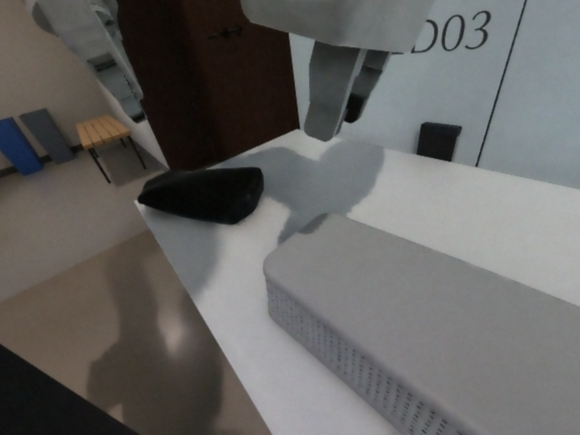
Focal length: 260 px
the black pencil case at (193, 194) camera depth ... 35.2 cm.
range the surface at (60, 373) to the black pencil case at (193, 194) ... 123.0 cm.
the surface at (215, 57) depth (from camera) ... 166.9 cm.
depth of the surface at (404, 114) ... 42.7 cm.
